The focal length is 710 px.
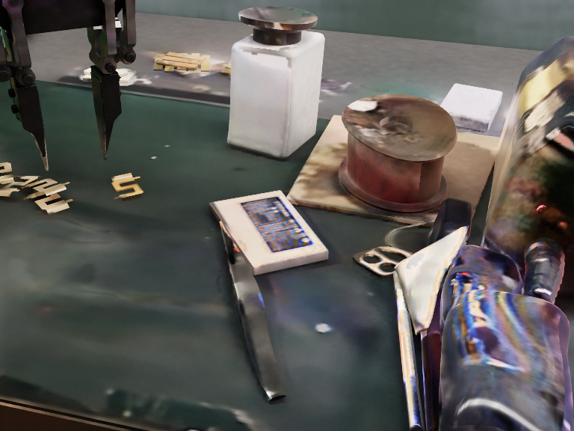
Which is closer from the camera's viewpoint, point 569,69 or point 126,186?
point 569,69

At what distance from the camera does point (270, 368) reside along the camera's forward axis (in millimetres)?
322

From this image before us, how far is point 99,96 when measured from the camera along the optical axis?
1.434 ft

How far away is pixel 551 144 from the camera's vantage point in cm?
33.8

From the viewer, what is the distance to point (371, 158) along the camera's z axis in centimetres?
43.4

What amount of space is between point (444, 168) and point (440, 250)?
0.136 m

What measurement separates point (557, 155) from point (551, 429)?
0.459 feet

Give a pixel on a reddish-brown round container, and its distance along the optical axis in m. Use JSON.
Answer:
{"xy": [386, 144], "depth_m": 0.426}

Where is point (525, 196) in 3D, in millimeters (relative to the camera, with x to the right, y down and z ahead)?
(120, -10, 355)

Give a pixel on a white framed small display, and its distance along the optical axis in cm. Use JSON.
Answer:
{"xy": [256, 238], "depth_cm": 40.7}

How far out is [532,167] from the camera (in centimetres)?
34.6

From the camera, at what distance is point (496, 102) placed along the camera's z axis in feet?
1.868

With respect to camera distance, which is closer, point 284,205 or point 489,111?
point 284,205

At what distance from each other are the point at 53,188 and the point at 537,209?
0.289m

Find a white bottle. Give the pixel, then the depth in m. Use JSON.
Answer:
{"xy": [273, 112], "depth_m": 0.489}

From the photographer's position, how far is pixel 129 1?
15.94 inches

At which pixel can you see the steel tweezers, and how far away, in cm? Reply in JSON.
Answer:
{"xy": [244, 303], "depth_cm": 35.6}

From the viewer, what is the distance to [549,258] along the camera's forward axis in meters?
0.347

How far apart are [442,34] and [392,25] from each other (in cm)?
5.7

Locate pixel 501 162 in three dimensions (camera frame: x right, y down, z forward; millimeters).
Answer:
(133, -33, 438)

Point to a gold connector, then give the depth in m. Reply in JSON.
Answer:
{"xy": [119, 178], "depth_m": 0.472}

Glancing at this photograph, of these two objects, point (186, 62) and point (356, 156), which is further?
point (186, 62)
